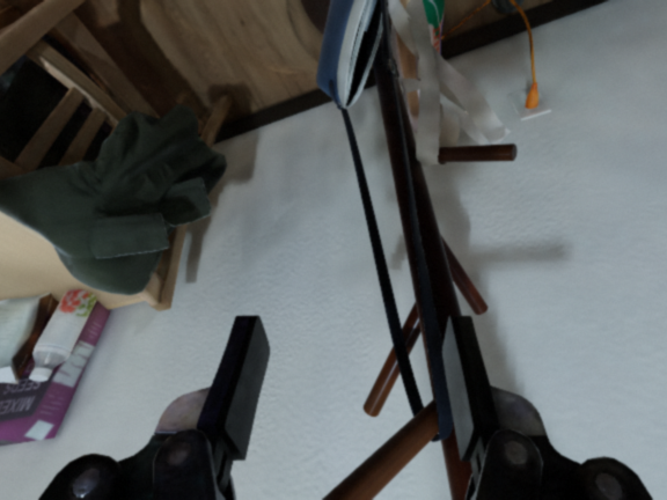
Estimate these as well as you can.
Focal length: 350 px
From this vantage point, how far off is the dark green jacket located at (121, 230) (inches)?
24 in.
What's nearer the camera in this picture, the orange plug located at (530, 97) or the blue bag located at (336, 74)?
The blue bag.
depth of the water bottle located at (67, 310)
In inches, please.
35 in.
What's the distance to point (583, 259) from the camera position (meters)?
0.57 m.
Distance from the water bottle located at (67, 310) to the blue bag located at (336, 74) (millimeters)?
811 mm.
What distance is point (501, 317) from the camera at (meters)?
0.57 m.
